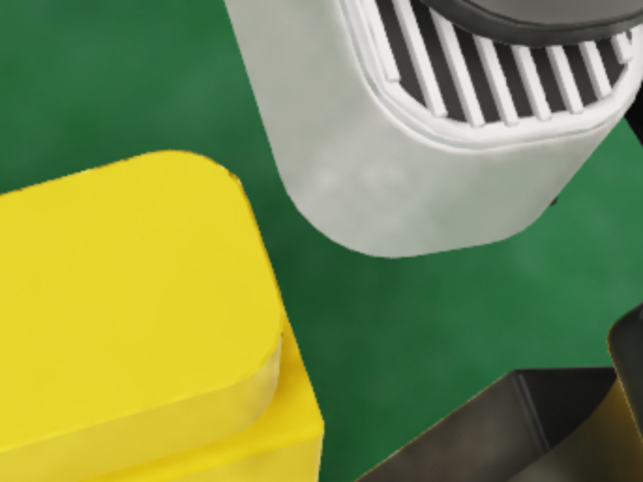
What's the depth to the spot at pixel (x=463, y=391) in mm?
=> 558
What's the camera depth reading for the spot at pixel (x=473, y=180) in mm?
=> 371
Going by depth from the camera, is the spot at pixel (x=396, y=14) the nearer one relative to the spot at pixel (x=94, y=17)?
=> Yep
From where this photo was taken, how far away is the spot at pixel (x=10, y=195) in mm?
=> 504
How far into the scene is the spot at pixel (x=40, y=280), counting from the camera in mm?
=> 501
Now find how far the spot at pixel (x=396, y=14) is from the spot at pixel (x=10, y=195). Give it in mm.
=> 142
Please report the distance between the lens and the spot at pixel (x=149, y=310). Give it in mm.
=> 500
